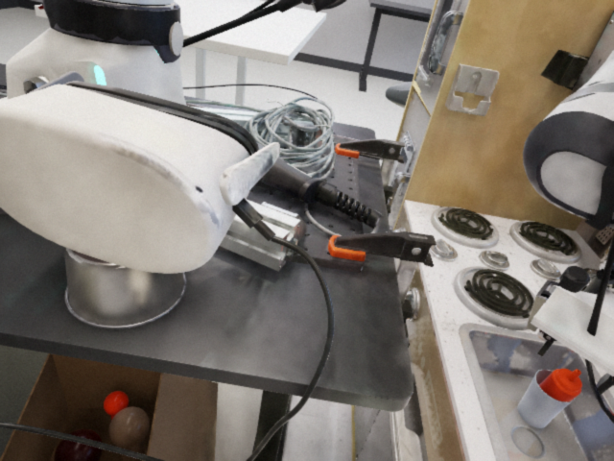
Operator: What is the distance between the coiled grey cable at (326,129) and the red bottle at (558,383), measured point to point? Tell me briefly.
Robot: About 17.6 in.
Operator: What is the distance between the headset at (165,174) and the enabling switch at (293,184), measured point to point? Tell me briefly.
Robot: About 10.1 in.
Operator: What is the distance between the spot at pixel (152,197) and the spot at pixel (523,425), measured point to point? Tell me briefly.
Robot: About 21.9 in.
